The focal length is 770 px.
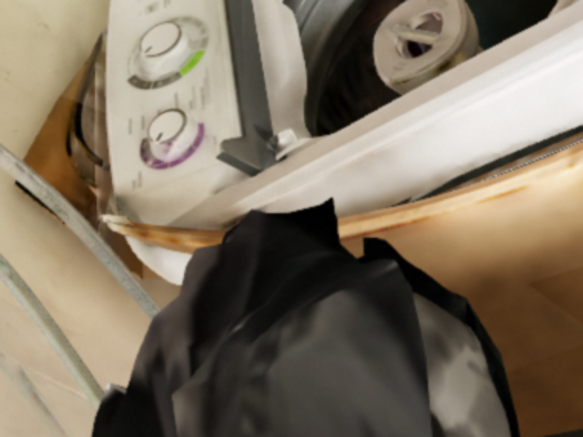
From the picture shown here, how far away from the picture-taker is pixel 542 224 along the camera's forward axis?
0.695 metres

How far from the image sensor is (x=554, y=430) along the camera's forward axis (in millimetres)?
1258

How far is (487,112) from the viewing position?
64.6cm

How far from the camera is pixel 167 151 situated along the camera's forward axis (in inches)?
31.77

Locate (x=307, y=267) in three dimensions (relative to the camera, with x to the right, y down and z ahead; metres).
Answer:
(0.004, 0.014, 0.217)

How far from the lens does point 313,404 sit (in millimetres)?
163

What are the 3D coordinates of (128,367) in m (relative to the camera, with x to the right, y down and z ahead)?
(-0.183, 0.167, 0.844)

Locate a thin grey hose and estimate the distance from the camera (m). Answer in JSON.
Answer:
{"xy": [125, 275], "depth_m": 0.692}

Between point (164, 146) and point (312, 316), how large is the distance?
650 millimetres

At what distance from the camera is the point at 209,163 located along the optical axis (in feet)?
2.595

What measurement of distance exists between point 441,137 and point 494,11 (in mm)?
667

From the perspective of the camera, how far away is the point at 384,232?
660 mm

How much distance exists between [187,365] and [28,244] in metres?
0.630

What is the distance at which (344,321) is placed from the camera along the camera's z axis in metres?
0.169
